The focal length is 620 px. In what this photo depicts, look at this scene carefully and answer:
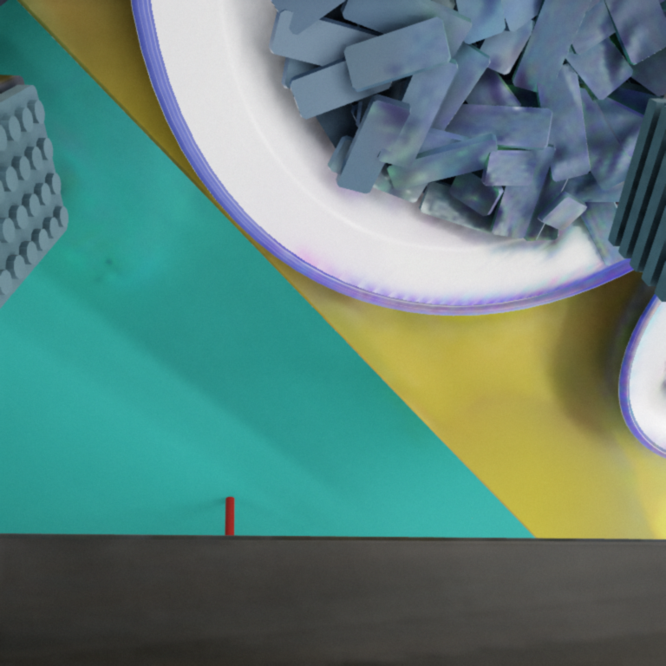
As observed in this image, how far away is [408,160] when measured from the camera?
0.190 metres

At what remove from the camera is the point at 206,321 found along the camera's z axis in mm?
1226

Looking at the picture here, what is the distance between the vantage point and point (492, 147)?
7.40 inches

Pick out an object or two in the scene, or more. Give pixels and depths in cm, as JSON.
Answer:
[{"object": "grey blue key", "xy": [359, 156], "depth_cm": 18.9}]

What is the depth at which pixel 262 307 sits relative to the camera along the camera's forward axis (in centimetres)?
121.9

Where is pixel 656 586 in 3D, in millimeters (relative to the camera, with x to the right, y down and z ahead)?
(11, 9, 21)

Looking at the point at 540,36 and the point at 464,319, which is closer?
the point at 540,36

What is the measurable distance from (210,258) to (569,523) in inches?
33.47

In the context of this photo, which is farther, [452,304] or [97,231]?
[97,231]

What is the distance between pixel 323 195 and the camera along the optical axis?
206 millimetres

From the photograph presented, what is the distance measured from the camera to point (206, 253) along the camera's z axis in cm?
112.0

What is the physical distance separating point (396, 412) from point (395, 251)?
1290mm

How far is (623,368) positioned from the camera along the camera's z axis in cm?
27.3

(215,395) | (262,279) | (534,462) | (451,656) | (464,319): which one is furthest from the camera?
(215,395)

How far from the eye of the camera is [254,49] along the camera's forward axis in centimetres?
17.7

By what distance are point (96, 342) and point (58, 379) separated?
0.135 metres

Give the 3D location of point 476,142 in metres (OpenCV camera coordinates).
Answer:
(0.043, -0.057, 0.187)

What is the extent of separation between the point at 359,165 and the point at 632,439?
26.0 cm
